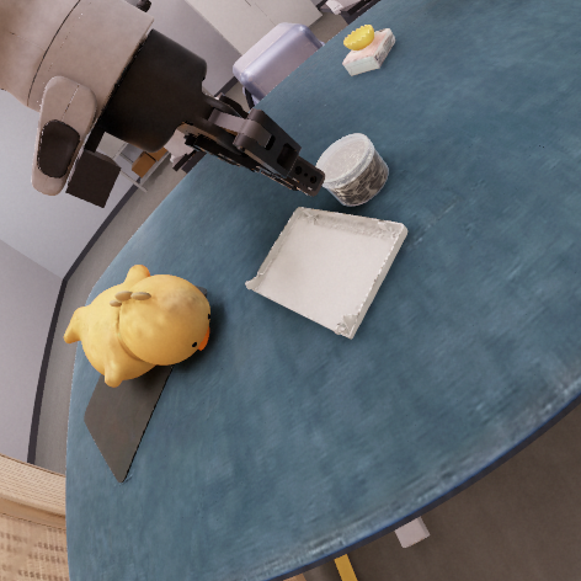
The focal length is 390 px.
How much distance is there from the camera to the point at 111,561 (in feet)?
1.139

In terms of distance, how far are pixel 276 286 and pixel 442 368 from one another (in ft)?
0.610

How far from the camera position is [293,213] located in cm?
39.5

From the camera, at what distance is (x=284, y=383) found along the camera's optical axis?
30.6 cm

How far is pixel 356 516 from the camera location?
21.2 cm

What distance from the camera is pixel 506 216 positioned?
9.33 inches

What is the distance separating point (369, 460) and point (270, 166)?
0.196m

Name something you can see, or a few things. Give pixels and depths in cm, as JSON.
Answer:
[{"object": "yellow plush toy", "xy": [147, 337], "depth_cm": 35.5}, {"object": "small box", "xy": [368, 56], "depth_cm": 44.2}, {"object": "white tray", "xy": [328, 278], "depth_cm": 32.4}]

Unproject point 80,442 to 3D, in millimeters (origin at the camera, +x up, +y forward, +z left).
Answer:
(-239, 526, 332)

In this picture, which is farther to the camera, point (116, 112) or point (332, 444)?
point (332, 444)

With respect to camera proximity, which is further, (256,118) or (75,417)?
(75,417)

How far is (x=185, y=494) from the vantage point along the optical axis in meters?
0.321

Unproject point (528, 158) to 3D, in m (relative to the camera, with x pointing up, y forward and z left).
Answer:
(0.098, 0.242, -0.177)

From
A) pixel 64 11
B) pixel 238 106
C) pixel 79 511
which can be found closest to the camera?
pixel 64 11

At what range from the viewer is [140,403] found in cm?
44.0

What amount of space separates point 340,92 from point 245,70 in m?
0.428

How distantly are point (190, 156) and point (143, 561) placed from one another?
745mm

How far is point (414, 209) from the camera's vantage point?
0.980ft
